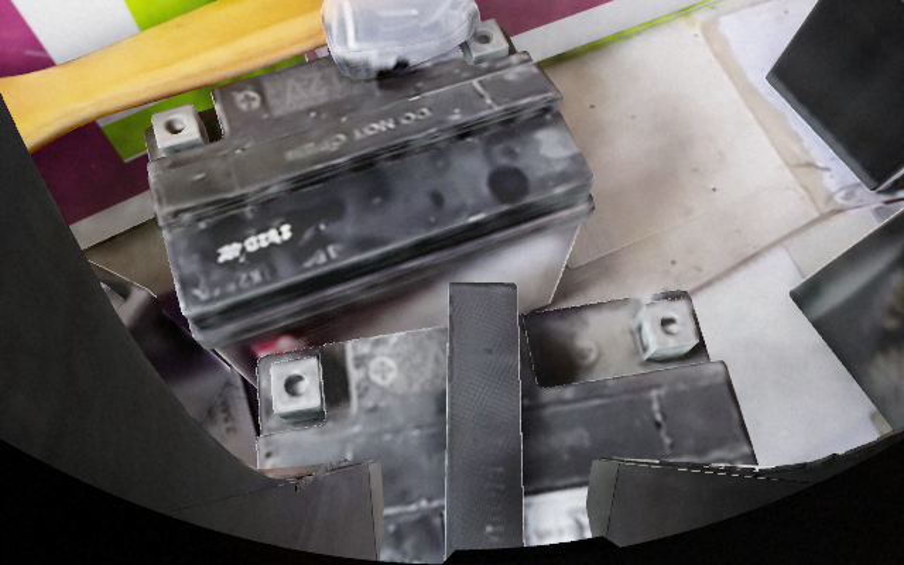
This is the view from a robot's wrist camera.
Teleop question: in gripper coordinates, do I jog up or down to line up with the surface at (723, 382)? Down.
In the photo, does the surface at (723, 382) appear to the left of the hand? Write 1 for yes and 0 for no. 0
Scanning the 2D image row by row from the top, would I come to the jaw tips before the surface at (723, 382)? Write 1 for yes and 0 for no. 0.
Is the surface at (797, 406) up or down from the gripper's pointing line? Down.
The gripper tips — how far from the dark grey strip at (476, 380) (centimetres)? 3.5 centimeters.
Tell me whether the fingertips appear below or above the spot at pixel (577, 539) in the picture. Above.
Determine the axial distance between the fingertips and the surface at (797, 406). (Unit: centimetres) 10.5 centimeters.
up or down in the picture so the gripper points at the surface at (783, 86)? Up.
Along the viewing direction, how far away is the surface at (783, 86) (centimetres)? 29.2 centimeters.
